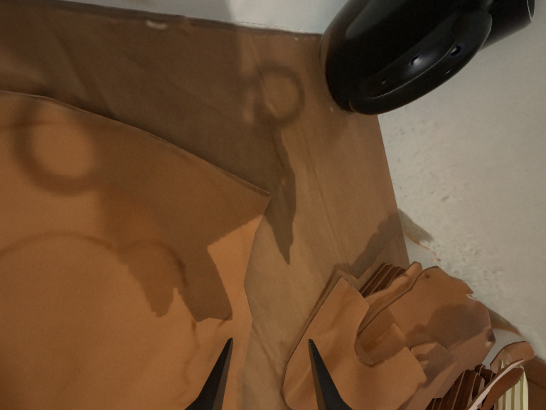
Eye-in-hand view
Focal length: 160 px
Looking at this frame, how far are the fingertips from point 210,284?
Approx. 2.0 inches.
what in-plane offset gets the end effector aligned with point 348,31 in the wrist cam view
Right: 2.2 inches, up: 7.7 inches.
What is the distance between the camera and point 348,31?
Approx. 4.6 inches.
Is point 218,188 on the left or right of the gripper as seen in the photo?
Left.
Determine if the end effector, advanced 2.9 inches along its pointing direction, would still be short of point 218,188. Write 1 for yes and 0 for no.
0
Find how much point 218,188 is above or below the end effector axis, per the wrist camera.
Up: 3.5 inches.
